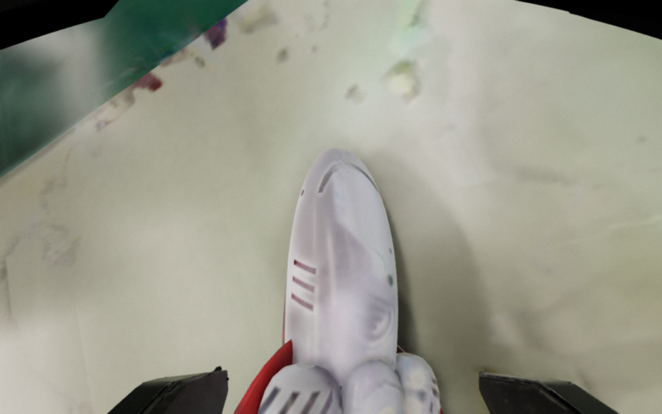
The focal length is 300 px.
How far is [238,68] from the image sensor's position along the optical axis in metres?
0.23

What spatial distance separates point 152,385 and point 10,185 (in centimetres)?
37.6

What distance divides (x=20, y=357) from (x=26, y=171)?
0.17 meters

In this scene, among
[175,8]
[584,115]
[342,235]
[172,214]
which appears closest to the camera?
[342,235]

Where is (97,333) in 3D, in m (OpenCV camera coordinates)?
(-0.188, 0.102, 0.244)

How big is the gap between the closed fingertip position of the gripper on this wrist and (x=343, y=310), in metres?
0.03

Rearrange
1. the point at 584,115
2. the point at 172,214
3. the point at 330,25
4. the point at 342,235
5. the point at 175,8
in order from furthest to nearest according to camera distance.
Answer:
the point at 175,8 → the point at 172,214 → the point at 330,25 → the point at 584,115 → the point at 342,235

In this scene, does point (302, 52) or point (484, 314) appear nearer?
point (484, 314)

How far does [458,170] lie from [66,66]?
44.0cm

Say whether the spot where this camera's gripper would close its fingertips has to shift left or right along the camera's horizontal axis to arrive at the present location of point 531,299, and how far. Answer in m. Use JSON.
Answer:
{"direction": "right", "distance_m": 0.095}

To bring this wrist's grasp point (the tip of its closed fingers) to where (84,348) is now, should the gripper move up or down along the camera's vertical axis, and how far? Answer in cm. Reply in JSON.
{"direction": "down", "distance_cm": 6.2}

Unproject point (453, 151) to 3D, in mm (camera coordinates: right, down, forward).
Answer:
(70, -32, 174)

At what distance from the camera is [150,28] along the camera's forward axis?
315mm

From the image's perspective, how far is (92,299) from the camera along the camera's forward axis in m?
0.25

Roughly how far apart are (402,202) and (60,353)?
0.31 meters

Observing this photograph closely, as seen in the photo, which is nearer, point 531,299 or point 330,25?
point 531,299

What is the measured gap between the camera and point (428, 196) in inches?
6.91

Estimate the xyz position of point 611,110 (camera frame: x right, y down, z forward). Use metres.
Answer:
(0.141, -0.048, 0.152)

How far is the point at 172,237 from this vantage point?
0.766ft

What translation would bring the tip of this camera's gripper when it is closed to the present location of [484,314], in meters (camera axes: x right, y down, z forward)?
(0.075, 0.003, 0.065)

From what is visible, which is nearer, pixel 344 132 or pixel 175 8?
pixel 344 132

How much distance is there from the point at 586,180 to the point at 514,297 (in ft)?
0.22

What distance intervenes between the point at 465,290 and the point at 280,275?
112 millimetres

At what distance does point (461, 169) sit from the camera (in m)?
0.17

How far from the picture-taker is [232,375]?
203mm

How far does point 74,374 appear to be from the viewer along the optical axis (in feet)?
0.81

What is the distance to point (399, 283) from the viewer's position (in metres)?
0.17
